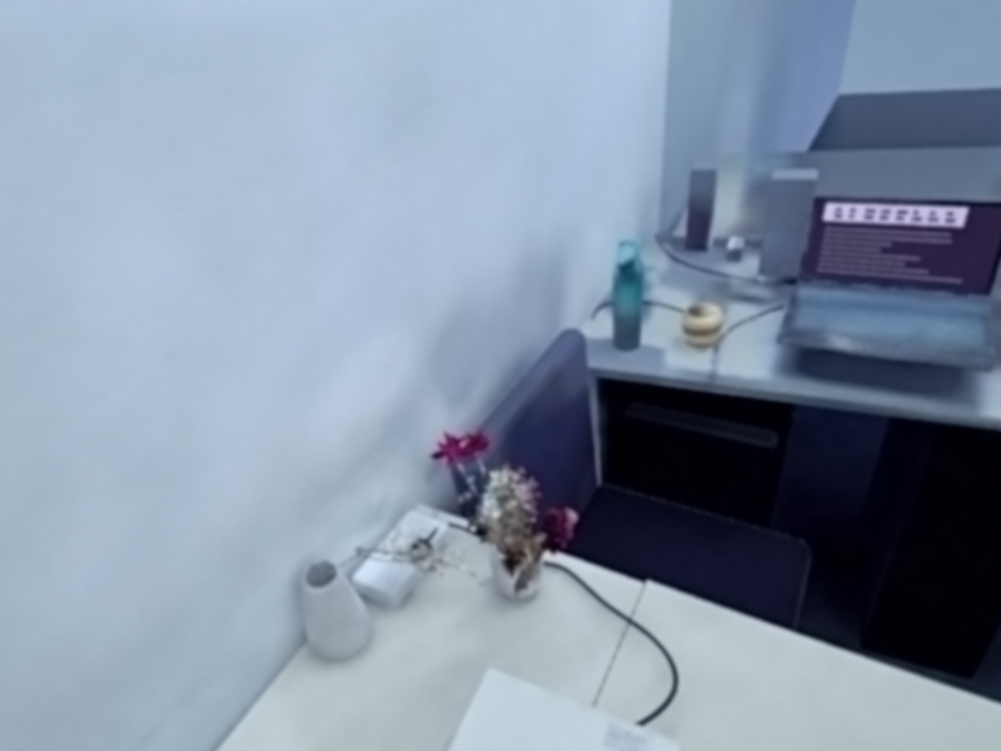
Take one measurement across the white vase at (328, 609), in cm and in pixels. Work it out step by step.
Actual span ≈ 13.8 cm
Edge pixels: (307, 567), (353, 657)
Apparent span = √((353 − 307)² + (657 − 567)²) = 101 px
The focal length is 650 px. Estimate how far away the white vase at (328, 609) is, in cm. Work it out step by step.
Distance = focal length × actual span ÷ apparent span = 650 × 13.8 ÷ 101 = 88.8 cm
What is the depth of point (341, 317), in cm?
83.4
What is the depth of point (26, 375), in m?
0.528
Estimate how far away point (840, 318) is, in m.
1.371
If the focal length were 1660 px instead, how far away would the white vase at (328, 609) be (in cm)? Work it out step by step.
Distance = focal length × actual span ÷ apparent span = 1660 × 13.8 ÷ 101 = 226.8 cm
